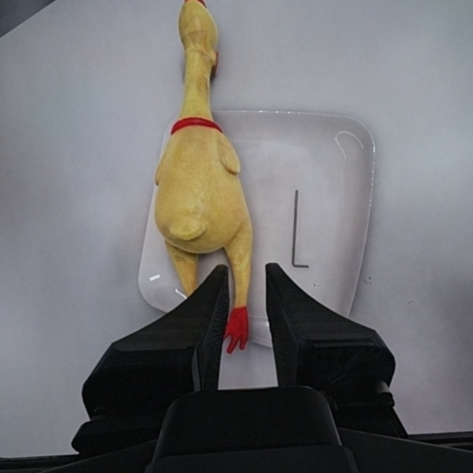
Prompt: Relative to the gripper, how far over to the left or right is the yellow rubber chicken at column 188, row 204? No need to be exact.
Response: left by 2 inches

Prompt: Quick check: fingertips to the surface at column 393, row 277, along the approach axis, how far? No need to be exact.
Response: approx. 3 inches

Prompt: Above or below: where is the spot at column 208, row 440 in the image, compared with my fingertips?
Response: below

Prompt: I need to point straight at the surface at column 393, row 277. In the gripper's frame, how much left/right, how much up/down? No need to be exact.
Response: right by 5 inches, down by 2 inches

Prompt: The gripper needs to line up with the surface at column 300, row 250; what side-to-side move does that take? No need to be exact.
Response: right by 2 inches

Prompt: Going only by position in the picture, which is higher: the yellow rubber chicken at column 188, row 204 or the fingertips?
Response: the yellow rubber chicken at column 188, row 204

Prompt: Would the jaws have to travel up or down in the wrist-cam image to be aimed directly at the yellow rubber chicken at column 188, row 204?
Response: up

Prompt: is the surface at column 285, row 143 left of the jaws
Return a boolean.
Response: false

